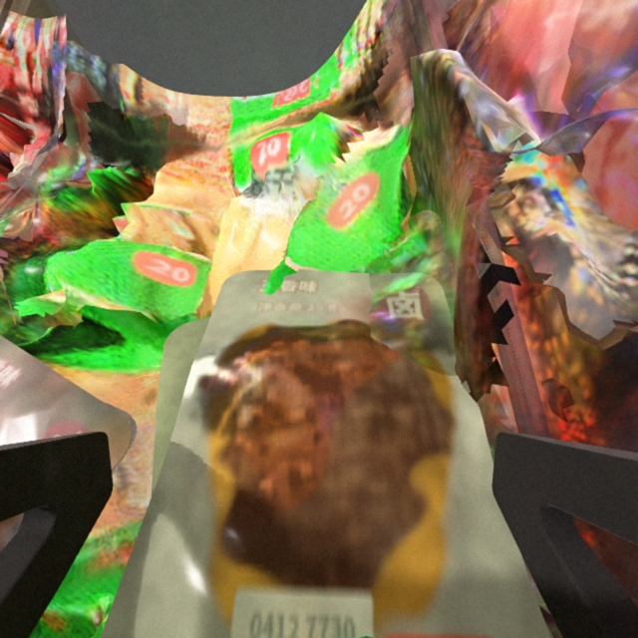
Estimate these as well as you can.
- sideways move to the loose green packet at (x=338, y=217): 0.4 inches right.
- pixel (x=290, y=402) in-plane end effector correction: 0.1 inches left, 0.3 inches up.
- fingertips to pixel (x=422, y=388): 1.2 inches right, 0.4 inches up, 0.6 inches forward.
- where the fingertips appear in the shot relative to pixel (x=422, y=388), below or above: Below.
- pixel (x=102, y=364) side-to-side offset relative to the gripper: 3.7 inches left.
